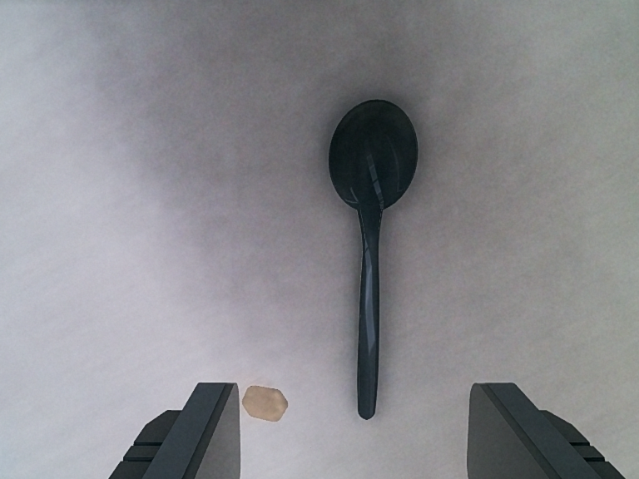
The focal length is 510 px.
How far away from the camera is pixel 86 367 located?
0.194 m

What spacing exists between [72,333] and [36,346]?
0.015 metres

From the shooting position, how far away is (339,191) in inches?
6.83

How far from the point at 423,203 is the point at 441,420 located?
0.287 feet

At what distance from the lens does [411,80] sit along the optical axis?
17.1cm

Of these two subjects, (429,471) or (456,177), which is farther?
(429,471)

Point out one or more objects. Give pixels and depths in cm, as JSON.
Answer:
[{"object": "black spoon", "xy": [378, 156], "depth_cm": 17.4}]

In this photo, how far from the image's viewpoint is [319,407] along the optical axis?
0.651 ft

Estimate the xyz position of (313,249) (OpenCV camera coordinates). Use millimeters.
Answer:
(-2, 4, 184)

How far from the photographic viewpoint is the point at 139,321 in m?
0.190

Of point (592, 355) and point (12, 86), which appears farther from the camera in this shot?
point (592, 355)

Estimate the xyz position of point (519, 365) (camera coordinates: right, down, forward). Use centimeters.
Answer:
(7.7, 4.9, 19.5)

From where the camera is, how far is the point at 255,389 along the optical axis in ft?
0.644

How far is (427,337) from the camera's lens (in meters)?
0.192

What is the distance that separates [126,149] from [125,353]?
77 mm

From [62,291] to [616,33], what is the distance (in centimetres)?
21.3

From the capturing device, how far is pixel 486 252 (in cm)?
18.5
